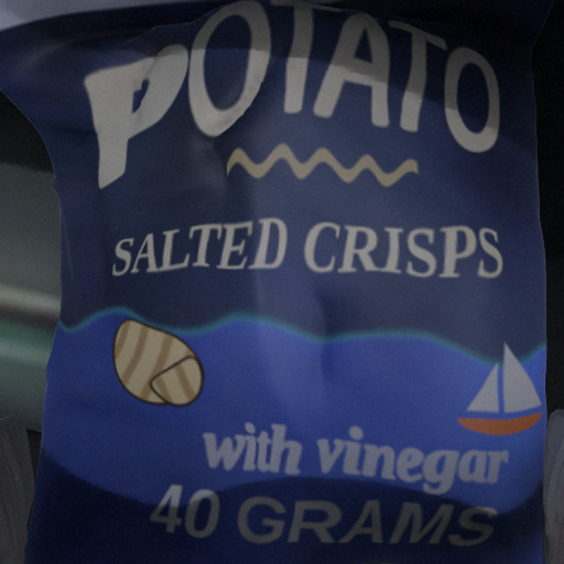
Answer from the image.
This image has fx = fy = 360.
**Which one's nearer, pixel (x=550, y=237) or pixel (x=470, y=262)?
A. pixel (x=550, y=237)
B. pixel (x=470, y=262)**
B

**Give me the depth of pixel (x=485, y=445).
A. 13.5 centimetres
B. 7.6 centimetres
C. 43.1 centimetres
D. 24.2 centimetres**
B

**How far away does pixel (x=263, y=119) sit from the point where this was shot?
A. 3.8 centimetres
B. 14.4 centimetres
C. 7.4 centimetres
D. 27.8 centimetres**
C

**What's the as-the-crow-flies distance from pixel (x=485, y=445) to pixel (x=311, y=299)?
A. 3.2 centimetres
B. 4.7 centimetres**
B

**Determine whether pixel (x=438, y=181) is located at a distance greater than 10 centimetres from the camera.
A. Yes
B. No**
B

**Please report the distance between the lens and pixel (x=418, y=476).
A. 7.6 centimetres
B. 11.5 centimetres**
A

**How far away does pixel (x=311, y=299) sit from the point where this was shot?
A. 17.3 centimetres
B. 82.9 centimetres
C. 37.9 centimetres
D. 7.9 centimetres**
D

